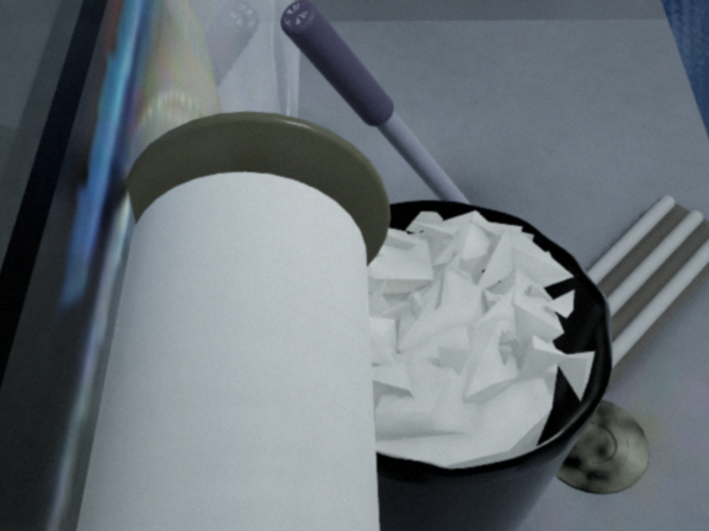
The estimated distance from the surface at (14, 430) to the surface at (556, 500) is 845 mm.
From the lens, the surface at (539, 106) is about 1304 mm away.
The distance of the surface at (385, 145) from the surface at (368, 81) is about 441 mm.
Of the surface at (492, 368) and the surface at (533, 207), nearest the camera position is the surface at (492, 368).
Between the surface at (556, 500) and the surface at (385, 145), the lens is nearest to the surface at (556, 500).
